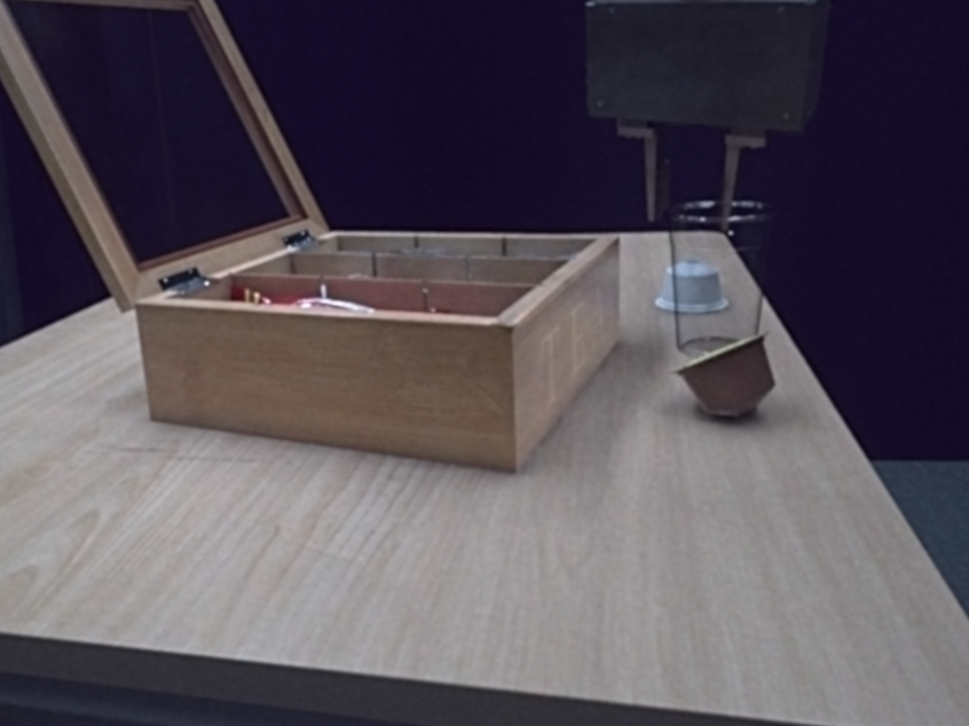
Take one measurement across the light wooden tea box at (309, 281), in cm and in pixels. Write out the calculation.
Physical size ≈ 35.6 cm
Opposite edges: (9, 96), (549, 430)
Apparent size = √((549 - 9)² + (430 - 96)²) = 635 px
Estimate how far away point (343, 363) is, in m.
0.444
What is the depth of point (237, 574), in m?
0.347
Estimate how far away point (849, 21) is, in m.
1.652
